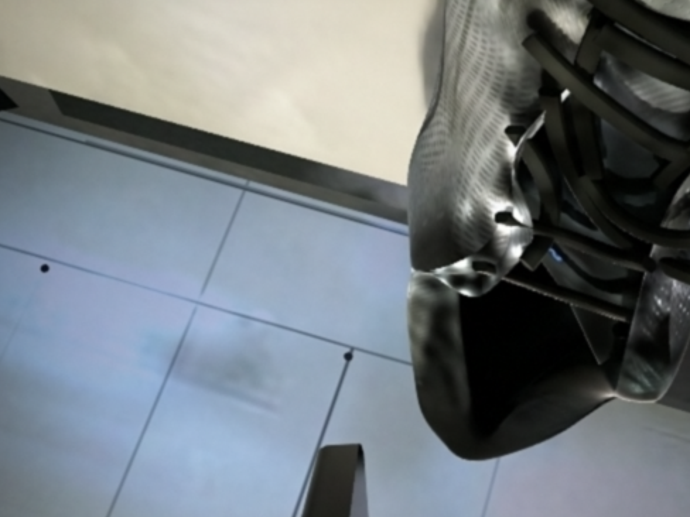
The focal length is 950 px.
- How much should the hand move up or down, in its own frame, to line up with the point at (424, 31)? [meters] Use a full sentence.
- The up/down offset of the point at (424, 31) from the tool axis, in the gripper's own frame, is 0.07 meters up.
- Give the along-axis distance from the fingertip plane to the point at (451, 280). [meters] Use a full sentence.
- Depth-wise, along the approach, the point at (451, 280) lies in front of the fingers by 0.10 meters.
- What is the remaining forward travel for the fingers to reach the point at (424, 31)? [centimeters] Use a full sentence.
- Along the tool axis, the point at (424, 31) sits beyond the tool tip by 17 centimeters.
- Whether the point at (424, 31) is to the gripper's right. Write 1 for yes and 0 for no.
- 0
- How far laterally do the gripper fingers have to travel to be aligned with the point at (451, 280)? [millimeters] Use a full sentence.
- The horizontal offset in the image from the tool tip to the point at (451, 280) is 24 millimeters left.
